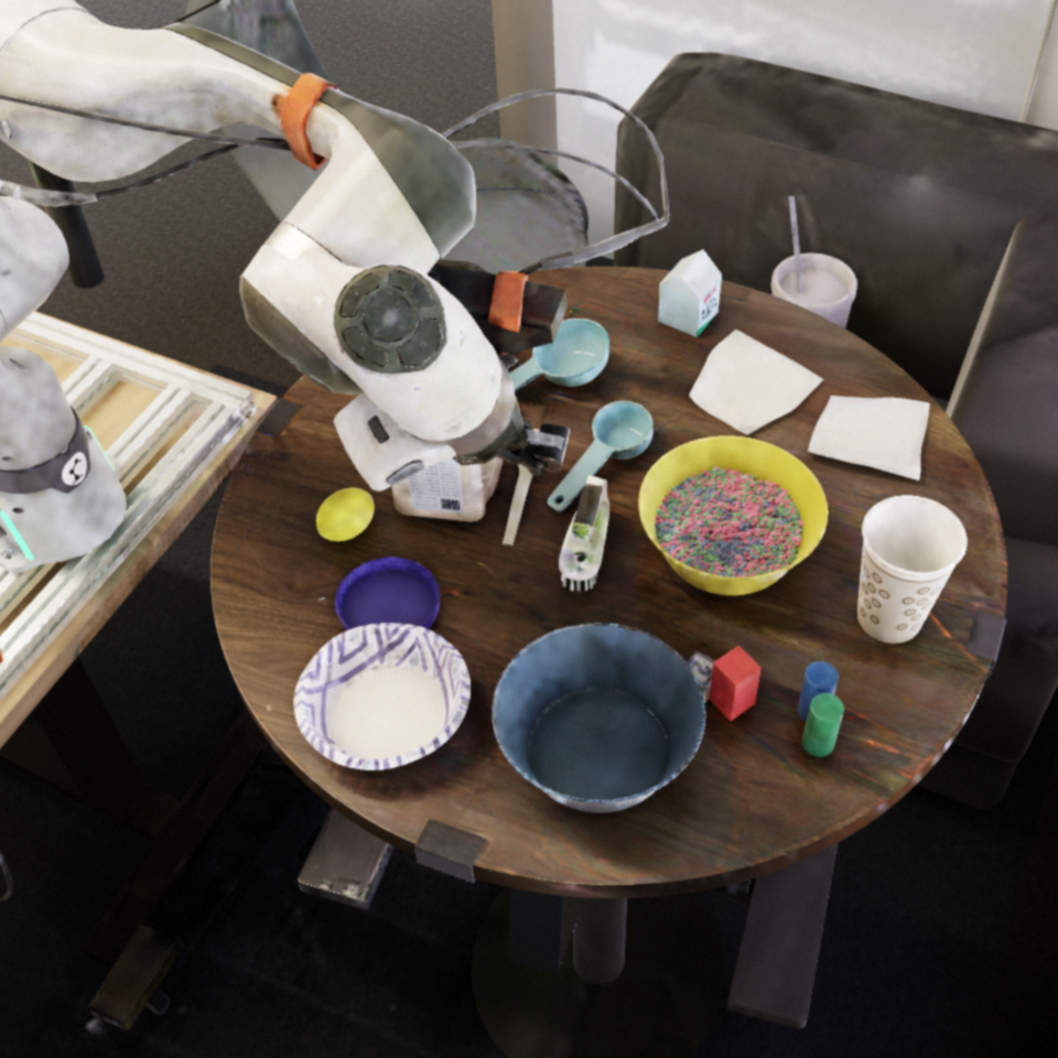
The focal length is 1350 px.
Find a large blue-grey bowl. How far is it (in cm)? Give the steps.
Position in the image: (583, 720)
Endpoints: (529, 643), (667, 782)
Size in pixels = √((667 - 529)² + (782 - 643)²) = 196 px
Real size ≈ 16.5 cm
Distance = focal length × real size / size in pixels = 1350 × 16.5 / 196 = 113.6 cm
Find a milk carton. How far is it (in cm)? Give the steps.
Position in the image: (691, 288)
Endpoints: (666, 324), (715, 266)
Size in pixels = √((715 - 666)² + (324 - 266)²) = 76 px
Real size ≈ 8.4 cm
Distance = focal length × real size / size in pixels = 1350 × 8.4 / 76 = 149.2 cm
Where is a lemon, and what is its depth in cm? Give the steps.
Position in the image: (334, 514)
Endpoints: (323, 536), (367, 492)
Size in pixels = √((367 - 323)² + (536 - 492)²) = 62 px
Real size ≈ 5.9 cm
Distance = focal length × real size / size in pixels = 1350 × 5.9 / 62 = 128.5 cm
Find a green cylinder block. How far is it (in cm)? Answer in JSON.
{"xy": [814, 733], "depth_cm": 113.8}
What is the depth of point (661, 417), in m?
1.421
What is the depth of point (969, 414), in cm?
187.6
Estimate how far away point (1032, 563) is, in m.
1.908
